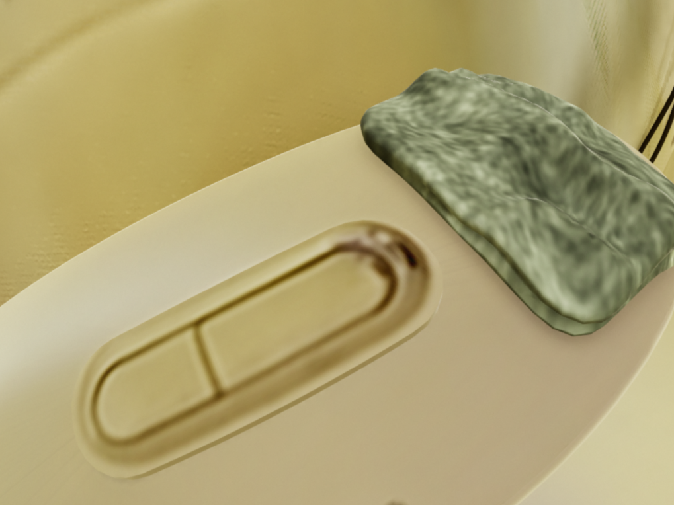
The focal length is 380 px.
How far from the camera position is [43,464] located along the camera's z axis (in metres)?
0.08

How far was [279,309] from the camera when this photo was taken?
10.2cm

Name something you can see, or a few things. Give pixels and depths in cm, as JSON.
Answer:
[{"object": "flush button plate", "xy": [417, 285], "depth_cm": 10.1}, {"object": "large flush button", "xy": [311, 319], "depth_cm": 9.9}, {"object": "green cloth", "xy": [538, 185], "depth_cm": 10.5}, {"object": "small flush button", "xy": [175, 377], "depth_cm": 9.2}]

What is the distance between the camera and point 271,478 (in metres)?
0.07

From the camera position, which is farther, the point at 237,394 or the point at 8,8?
the point at 8,8

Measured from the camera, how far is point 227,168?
285 mm

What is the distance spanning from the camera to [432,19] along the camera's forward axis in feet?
0.89

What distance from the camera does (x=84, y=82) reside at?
0.19m

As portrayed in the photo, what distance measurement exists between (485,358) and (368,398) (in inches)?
1.23

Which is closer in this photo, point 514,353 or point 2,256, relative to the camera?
point 514,353

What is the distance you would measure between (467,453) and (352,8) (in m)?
0.28

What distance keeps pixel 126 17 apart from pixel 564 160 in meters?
0.24

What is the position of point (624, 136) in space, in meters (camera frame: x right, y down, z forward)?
(0.583, -0.240, 0.594)

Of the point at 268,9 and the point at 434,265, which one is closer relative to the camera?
the point at 434,265

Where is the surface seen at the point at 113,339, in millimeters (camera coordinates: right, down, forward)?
(-69, 26, 101)

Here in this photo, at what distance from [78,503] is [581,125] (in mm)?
210

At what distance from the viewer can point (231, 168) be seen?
28.6 cm

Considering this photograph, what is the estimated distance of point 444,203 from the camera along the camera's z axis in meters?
0.11
